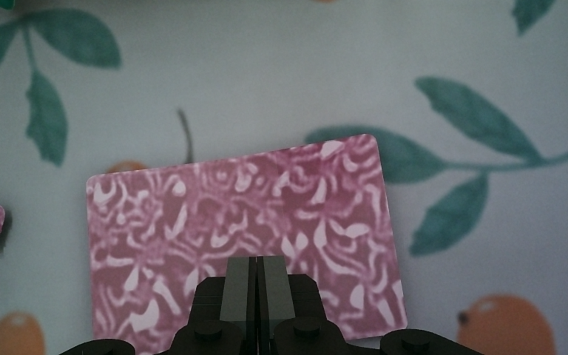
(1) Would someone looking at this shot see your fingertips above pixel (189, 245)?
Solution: No.
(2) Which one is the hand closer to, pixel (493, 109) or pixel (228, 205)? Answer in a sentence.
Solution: Relative to the fingertips, the closer of pixel (493, 109) and pixel (228, 205) is pixel (228, 205).
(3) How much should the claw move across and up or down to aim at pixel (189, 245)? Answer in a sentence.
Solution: The horizontal and vertical correction to target pixel (189, 245) is 19 millimetres to the left and 3 millimetres up.
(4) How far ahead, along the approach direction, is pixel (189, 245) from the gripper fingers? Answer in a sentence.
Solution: Measured along the approach axis, the fingertips are short of pixel (189, 245) by 35 millimetres.
